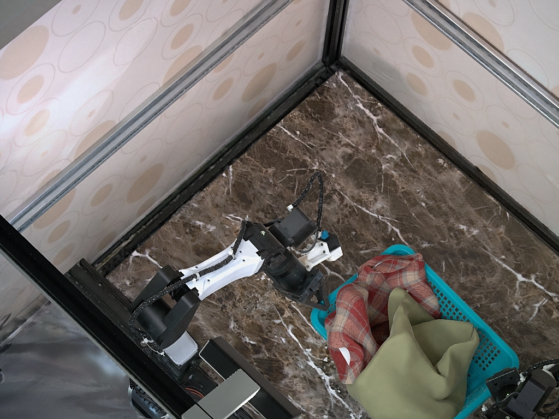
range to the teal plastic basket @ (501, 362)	10.3 feet.
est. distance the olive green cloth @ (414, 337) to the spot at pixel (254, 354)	1.2 feet.
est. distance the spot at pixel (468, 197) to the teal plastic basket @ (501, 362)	1.4 feet.
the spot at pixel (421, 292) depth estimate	10.4 feet.
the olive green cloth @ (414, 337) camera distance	9.9 feet.
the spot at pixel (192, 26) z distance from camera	9.5 feet.
